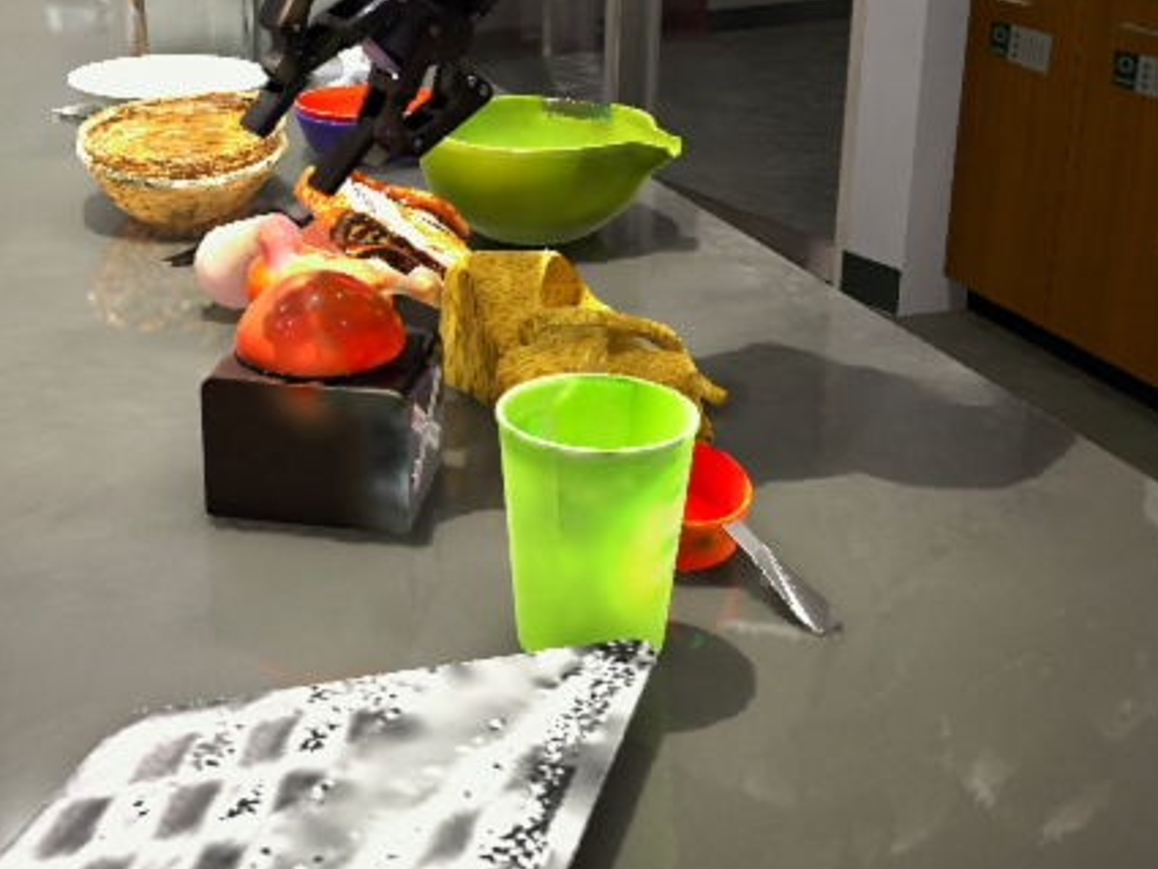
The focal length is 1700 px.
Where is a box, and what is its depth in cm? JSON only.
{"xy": [282, 426], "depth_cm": 86.3}
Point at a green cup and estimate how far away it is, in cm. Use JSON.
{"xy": [622, 439], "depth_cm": 77.7}
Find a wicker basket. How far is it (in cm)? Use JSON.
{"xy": [205, 143], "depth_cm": 153.2}
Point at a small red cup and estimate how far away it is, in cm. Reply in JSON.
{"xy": [720, 532], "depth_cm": 81.7}
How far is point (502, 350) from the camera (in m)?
0.965
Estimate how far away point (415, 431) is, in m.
0.868
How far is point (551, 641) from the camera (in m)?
0.739
